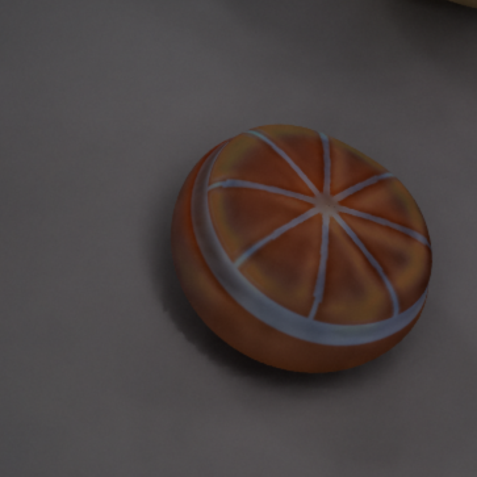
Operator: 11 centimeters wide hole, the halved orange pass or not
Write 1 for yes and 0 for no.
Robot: 1
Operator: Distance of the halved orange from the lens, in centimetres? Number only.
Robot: 56.0
